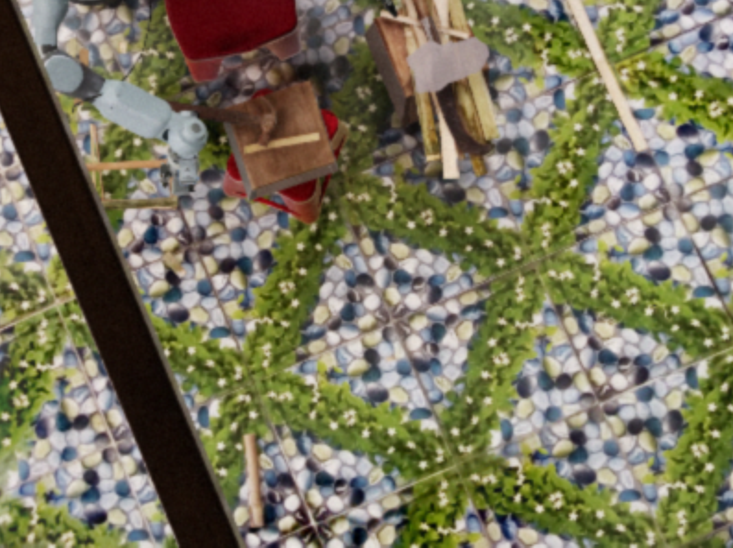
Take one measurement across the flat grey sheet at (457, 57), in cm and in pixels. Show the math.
Physical span ≈ 19.4 cm
Edges: (413, 72), (487, 48)
Span in pixels = √((487 - 413)² + (72 - 48)²) = 78 px
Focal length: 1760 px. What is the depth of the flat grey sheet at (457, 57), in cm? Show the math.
Distance = focal length × physical span / span in pixels = 1760 × 19.4 / 78 = 437.7 cm
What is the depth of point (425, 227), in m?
4.72
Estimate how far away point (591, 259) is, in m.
4.66
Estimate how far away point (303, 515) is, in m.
4.63
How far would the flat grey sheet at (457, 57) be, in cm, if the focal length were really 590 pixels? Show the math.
Distance = focal length × physical span / span in pixels = 590 × 19.4 / 78 = 146.7 cm
